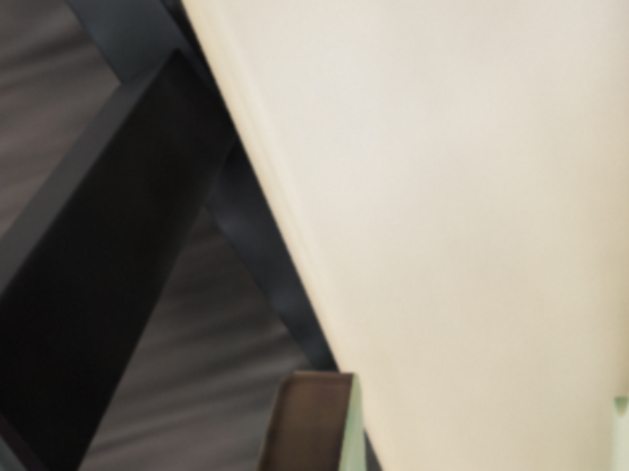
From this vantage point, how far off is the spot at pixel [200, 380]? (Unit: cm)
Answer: 149.3 centimetres.
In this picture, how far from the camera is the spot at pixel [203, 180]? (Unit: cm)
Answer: 114.2 centimetres.
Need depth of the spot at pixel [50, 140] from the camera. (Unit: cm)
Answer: 143.0 centimetres.
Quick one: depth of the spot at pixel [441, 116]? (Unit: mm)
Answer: 314 millimetres.
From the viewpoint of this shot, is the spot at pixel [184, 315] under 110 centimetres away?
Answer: No.
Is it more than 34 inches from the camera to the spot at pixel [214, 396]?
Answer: Yes.
